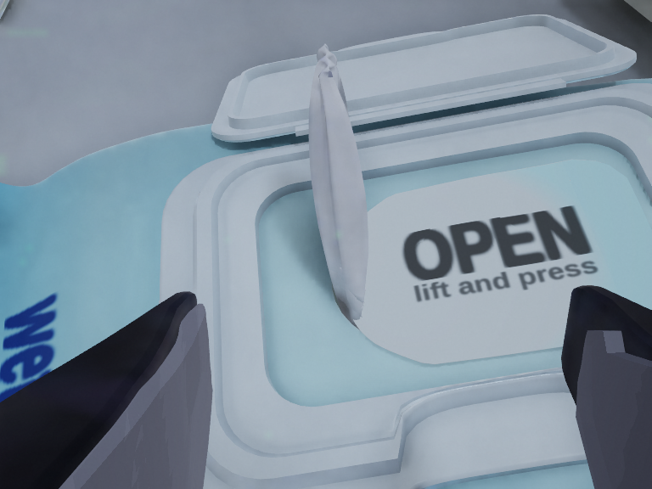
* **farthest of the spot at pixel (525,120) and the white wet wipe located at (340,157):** the spot at pixel (525,120)
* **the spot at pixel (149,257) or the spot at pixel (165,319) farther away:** the spot at pixel (149,257)
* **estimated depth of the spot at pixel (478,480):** 109mm
